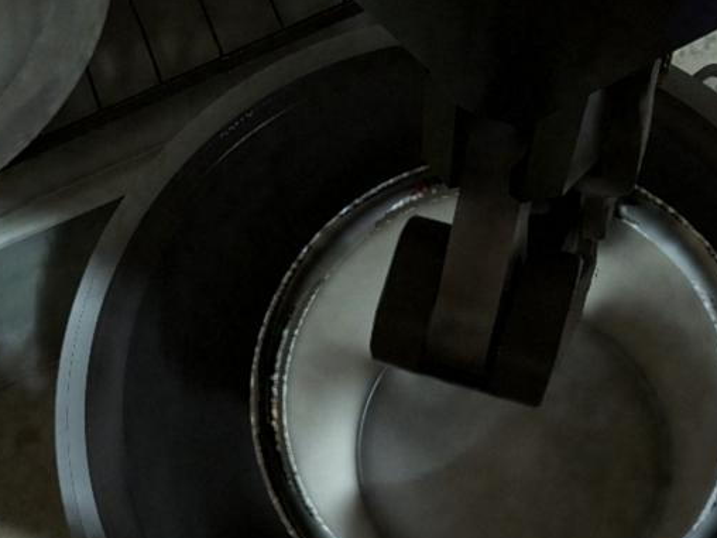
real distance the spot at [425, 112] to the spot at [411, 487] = 16.5 cm
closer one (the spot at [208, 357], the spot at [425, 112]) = The spot at [425, 112]
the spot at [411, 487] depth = 27.7 cm
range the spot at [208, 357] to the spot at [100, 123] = 18.5 cm
